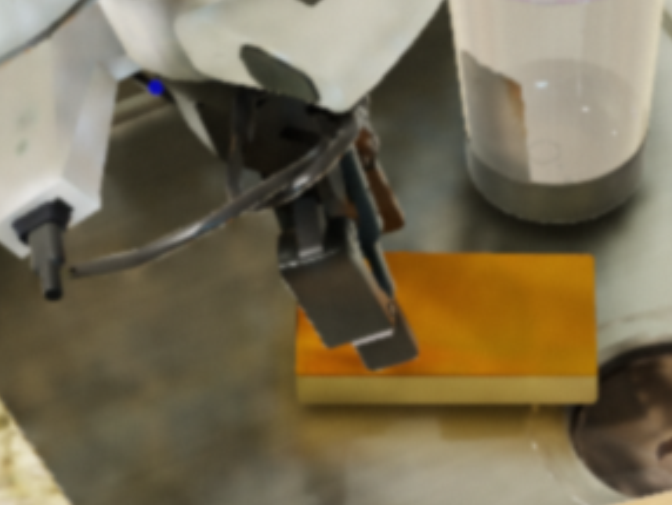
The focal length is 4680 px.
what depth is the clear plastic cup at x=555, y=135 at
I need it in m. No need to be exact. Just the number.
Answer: 1.8
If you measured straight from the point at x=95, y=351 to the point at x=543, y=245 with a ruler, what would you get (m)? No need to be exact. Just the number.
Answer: 0.2
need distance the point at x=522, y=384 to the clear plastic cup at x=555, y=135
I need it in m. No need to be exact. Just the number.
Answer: 0.1
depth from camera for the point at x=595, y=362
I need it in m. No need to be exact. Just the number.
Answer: 1.8
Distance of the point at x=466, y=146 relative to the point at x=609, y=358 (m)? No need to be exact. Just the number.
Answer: 0.1
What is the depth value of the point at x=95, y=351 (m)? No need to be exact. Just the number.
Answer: 1.8
